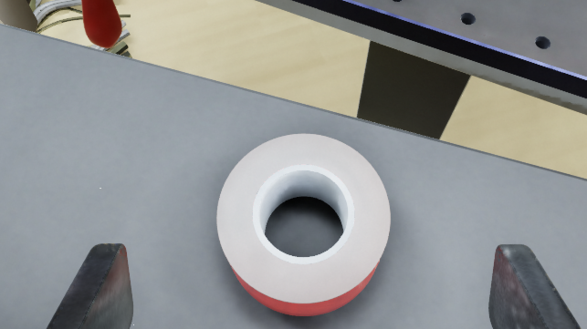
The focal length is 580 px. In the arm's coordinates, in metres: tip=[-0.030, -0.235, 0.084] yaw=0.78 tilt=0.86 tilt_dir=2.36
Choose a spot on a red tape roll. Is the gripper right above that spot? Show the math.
Red tape roll: at (351, 260)
Going straight down, the gripper lands at: (310, 259)
Error right in the image ≈ 0.011 m
Error up in the image ≈ 0.000 m
Image right, in the arm's axes = (cos(yaw), sin(yaw)) = (cos(0.78), sin(0.78)) = (0.711, 0.703)
Image up, in the arm's axes = (-sin(yaw), cos(yaw)) = (-0.703, 0.711)
Move = error right × image right + error up × image up = 0.011 × (0.711, 0.703) + 0.000 × (-0.703, 0.711) = (0.008, 0.008) m
Target = tip + move = (-0.030, -0.235) + (0.008, 0.008) = (-0.022, -0.227) m
Length of the move = √(0.008² + 0.008²) = 0.011 m
Lined up (within 0.02 m)? 0.011 < 0.02, so yes
